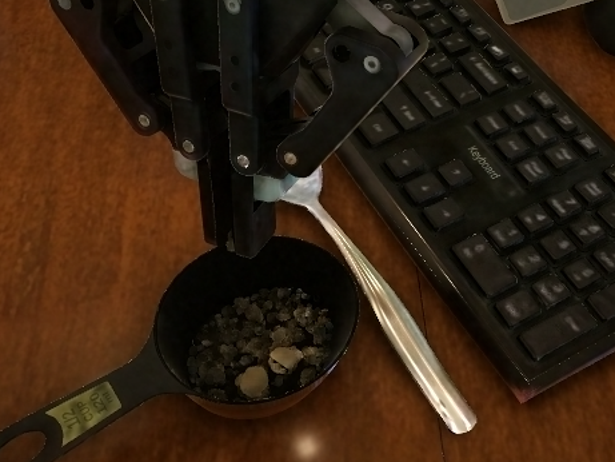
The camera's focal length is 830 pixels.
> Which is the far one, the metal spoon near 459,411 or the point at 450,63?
point at 450,63
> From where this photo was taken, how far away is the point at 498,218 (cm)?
44
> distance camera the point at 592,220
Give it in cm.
43
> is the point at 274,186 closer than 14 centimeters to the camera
no
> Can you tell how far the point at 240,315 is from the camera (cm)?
41
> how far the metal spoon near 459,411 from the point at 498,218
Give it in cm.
11
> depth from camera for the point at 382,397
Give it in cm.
39
